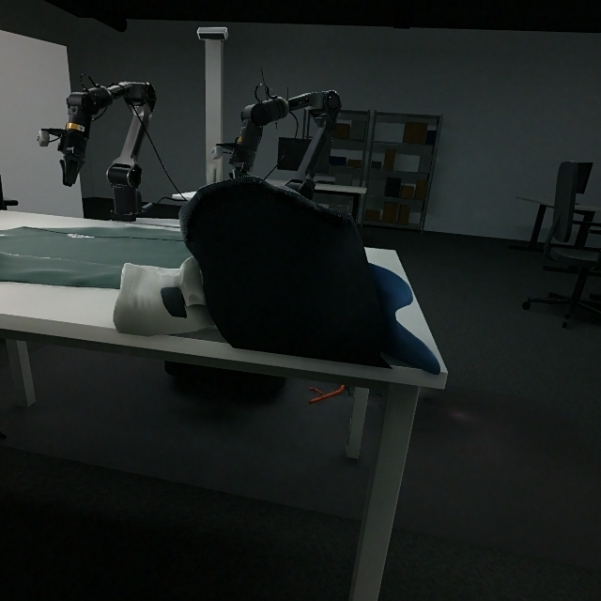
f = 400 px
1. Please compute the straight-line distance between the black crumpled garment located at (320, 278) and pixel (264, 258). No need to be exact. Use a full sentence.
Between the black crumpled garment located at (320, 278) and pixel (264, 258), the distance is 7 cm.
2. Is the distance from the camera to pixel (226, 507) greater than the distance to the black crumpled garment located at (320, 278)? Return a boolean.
true
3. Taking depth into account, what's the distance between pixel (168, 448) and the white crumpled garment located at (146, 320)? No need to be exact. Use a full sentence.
The Euclidean distance from pixel (168, 448) to the white crumpled garment located at (146, 320) measures 102 cm.
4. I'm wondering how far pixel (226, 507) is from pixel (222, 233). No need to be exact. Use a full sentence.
The direct distance between pixel (222, 233) and pixel (226, 507) works out to 99 cm.
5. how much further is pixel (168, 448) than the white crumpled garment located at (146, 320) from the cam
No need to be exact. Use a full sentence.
With the white crumpled garment located at (146, 320) set to zero depth, pixel (168, 448) sits at 86 cm.
